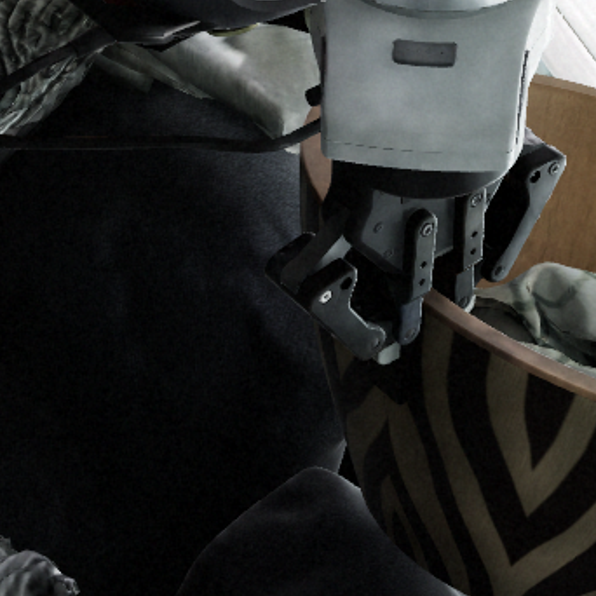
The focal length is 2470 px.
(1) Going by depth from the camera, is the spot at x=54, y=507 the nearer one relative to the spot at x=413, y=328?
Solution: no
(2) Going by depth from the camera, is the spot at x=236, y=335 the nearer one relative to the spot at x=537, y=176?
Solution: no
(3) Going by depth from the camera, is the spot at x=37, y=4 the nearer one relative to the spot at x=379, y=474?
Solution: no
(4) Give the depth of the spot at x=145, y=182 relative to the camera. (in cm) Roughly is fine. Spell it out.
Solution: one hundred thirty-nine centimetres
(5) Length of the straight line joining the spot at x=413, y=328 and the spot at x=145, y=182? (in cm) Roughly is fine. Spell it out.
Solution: forty-seven centimetres
